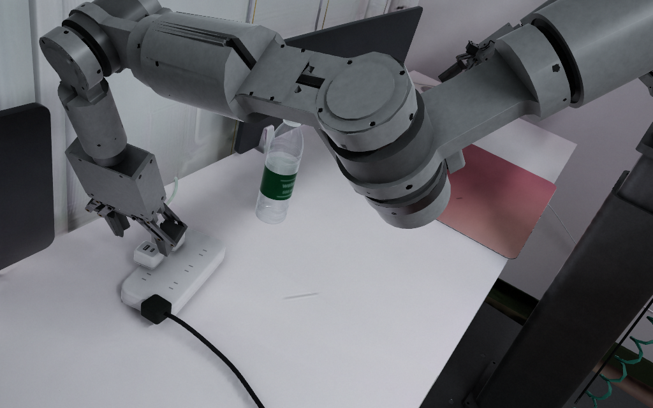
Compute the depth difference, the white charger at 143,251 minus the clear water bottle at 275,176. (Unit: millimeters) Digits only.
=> -152
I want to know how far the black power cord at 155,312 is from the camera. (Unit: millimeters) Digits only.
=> 736
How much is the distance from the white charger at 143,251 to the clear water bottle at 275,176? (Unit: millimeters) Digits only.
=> 264
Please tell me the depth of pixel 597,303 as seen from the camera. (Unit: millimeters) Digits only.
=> 965
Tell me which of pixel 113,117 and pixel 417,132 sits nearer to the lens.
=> pixel 417,132
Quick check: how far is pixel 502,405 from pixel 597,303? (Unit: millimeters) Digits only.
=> 332
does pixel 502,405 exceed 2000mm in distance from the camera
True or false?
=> False.
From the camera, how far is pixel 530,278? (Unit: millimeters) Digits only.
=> 2141
